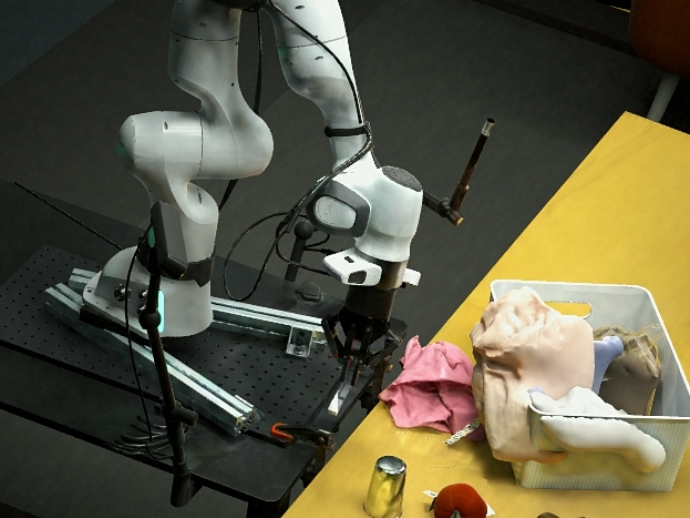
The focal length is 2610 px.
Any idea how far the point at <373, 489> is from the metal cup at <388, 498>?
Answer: approx. 0.03 metres
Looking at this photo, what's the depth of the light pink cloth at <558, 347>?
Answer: approx. 4.24 metres
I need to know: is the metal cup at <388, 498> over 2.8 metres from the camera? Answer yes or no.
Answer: yes
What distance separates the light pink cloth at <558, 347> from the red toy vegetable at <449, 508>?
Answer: approx. 0.32 metres
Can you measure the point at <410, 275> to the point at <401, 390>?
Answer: approx. 0.29 metres
